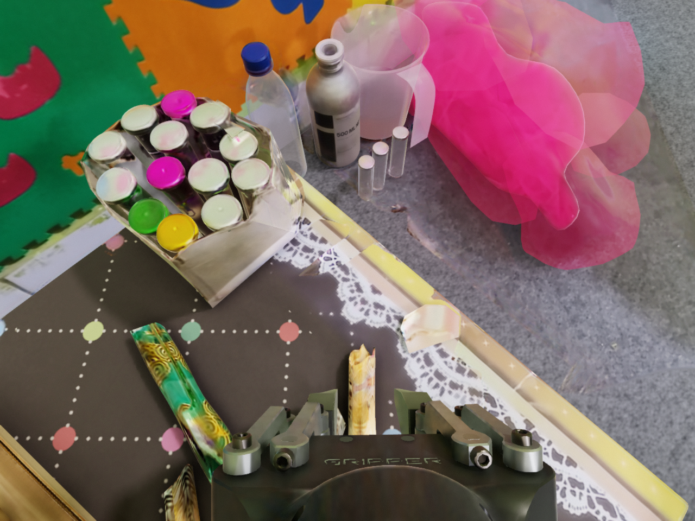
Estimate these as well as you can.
Please tell me the depth of the spot at pixel (163, 391) as seen from the camera. I'd estimate 0.242 metres.
Which has the lower depth value, the pink tulle at (529, 153) or the long gold roll at (357, 401)? The long gold roll sits closer.
Please identify which of the spot at pixel (357, 155) and the green roll at (183, 389) is nearest the camera. The green roll at (183, 389) is closest.
which is nearer, the white-capped container at (112, 192) or the spot at pixel (261, 484) The spot at pixel (261, 484) is the nearer one.
Now find how far the white-capped container at (112, 192) is from the long gold roll at (357, 401). Straight line: 0.184 metres.
Need to know if the spot at pixel (515, 488) is further from the camera than the spot at pixel (81, 293). (yes/no) No
